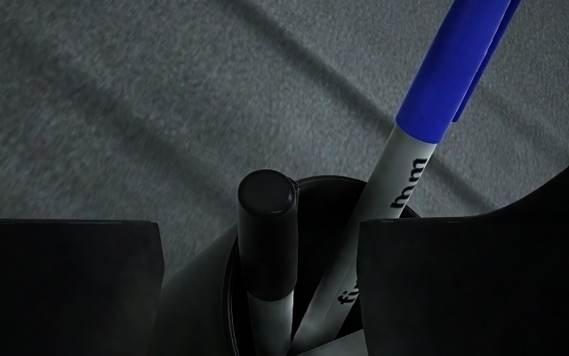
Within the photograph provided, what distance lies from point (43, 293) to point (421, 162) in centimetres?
12.7

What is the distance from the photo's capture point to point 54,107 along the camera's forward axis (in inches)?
10.64

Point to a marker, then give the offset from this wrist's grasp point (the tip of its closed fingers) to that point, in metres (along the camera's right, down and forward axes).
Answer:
[259, 240], offset (-0.001, 0.001, 0.013)

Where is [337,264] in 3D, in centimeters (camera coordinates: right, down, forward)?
(1.6, 2.6, 19.7)

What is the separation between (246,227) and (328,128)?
219mm

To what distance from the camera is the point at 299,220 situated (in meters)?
0.212

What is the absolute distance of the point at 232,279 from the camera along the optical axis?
0.521 ft

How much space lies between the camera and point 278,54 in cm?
34.9

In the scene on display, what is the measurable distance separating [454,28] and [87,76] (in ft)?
0.569

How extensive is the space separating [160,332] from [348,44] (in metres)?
0.236

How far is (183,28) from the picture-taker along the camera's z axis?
32.1 cm

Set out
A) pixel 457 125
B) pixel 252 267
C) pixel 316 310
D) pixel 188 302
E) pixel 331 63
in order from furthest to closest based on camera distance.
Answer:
pixel 457 125 → pixel 331 63 → pixel 316 310 → pixel 188 302 → pixel 252 267

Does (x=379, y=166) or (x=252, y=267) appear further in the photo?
(x=379, y=166)

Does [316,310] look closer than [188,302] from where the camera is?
No

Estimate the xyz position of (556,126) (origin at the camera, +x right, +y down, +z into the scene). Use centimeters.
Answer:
(18.8, -3.5, 46.1)

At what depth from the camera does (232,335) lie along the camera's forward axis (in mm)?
153

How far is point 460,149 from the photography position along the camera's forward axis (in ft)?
1.299

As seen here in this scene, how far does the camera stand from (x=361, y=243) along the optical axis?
4.55 inches
